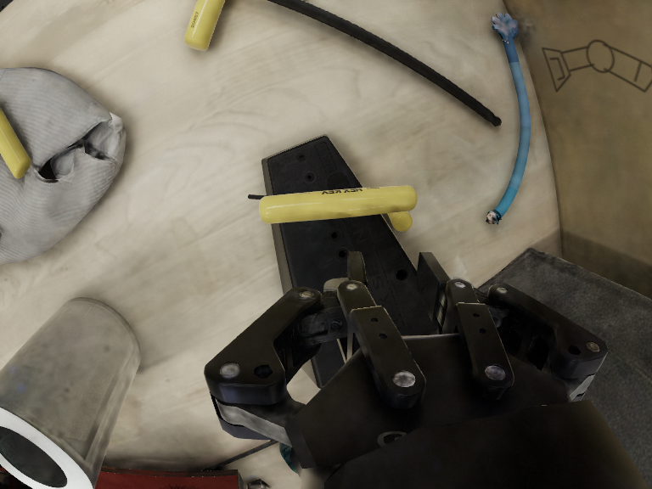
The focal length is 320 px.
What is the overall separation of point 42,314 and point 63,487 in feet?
0.595

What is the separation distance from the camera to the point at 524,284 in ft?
0.991

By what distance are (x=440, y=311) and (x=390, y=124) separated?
181mm

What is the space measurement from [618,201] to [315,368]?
1.148ft

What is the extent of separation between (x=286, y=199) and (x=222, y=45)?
0.535 ft

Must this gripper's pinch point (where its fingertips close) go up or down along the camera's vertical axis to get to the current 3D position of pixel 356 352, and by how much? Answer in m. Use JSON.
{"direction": "down", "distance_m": 0.021}

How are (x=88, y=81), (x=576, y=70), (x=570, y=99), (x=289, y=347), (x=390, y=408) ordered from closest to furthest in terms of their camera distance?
(x=390, y=408), (x=289, y=347), (x=88, y=81), (x=576, y=70), (x=570, y=99)

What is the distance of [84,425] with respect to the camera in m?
0.135

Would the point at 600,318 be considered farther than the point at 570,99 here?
No

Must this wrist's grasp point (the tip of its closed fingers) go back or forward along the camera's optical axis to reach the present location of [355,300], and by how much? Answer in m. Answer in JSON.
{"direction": "back", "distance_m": 0.058}

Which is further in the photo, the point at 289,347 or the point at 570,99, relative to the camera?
the point at 570,99

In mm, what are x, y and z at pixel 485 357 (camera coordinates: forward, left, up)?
(77, -45, -32)

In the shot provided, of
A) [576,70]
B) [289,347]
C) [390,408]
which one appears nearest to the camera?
[390,408]

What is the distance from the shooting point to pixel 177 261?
246 mm

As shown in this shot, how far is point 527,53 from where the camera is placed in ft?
0.837

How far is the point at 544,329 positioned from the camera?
0.095m

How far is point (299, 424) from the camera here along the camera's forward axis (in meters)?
0.067

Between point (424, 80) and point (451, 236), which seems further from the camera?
point (451, 236)

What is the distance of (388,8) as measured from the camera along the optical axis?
0.224m

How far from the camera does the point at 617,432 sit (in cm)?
12.4

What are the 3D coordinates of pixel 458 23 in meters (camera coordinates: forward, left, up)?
(0.240, -0.131, 0.219)

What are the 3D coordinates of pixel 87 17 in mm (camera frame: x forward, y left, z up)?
(165, 205, 195)

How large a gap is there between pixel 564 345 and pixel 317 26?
268 millimetres

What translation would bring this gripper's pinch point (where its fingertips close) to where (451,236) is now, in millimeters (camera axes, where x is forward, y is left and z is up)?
(129, -91, 20)

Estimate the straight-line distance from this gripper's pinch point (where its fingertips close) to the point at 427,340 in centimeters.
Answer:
7.8

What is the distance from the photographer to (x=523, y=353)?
0.346 feet

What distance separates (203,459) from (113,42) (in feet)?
1.505
